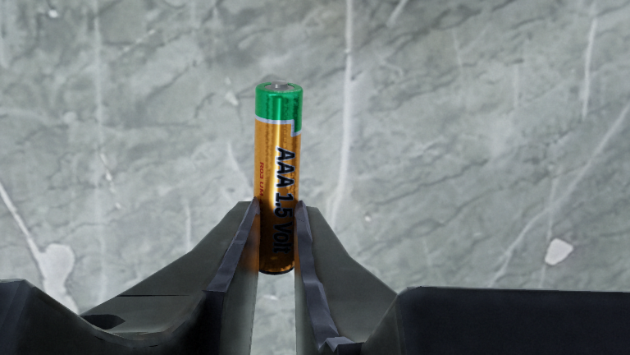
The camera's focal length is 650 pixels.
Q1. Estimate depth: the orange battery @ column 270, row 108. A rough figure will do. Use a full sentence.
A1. In this image, the depth of the orange battery @ column 270, row 108 is roughly 0.13 meters.

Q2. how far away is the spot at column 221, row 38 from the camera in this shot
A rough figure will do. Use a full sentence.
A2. The z-distance from the camera to the spot at column 221, row 38 is 0.20 meters.

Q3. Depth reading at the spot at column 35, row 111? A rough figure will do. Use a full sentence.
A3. The estimated depth of the spot at column 35, row 111 from the camera is 0.21 meters.

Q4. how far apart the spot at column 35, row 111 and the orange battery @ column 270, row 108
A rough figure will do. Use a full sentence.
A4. The estimated distance from the orange battery @ column 270, row 108 to the spot at column 35, row 111 is 0.11 meters.

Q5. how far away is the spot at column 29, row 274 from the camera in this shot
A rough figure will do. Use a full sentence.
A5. The camera depth at the spot at column 29, row 274 is 0.23 meters.

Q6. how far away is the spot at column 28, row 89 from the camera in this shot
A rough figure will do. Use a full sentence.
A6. From where the picture was taken, the spot at column 28, row 89 is about 0.20 meters away.

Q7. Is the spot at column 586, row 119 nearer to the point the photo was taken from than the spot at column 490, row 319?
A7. No.

